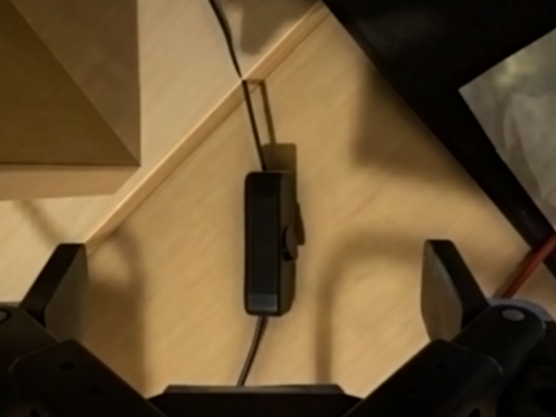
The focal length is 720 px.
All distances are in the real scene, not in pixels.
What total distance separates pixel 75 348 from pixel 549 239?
0.193m

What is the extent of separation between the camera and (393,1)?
26.9cm

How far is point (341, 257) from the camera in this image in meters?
0.296

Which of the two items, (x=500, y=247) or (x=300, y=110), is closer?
(x=500, y=247)

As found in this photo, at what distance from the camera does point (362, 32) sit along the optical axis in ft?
0.895

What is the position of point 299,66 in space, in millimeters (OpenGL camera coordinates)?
(9, 58, -297)

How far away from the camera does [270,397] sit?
0.400ft

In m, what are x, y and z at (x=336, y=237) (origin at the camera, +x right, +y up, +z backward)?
(0.024, -0.012, -0.296)

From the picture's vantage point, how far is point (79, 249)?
0.572ft

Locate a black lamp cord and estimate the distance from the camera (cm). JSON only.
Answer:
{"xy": [260, 331], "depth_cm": 29.9}

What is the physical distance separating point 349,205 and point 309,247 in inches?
0.97

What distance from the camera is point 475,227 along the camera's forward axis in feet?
0.912

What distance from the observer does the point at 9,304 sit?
154mm

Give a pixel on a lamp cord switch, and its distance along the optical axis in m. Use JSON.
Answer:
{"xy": [273, 272], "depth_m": 0.284}

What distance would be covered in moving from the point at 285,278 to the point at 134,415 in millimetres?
188

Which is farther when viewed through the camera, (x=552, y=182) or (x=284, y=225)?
(x=284, y=225)

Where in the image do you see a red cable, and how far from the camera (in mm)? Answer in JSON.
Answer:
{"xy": [546, 245], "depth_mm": 262}

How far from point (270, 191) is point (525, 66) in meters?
0.103

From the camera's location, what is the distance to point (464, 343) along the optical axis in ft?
0.430

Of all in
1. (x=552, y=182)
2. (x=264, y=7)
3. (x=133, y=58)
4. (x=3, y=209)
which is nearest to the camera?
(x=552, y=182)
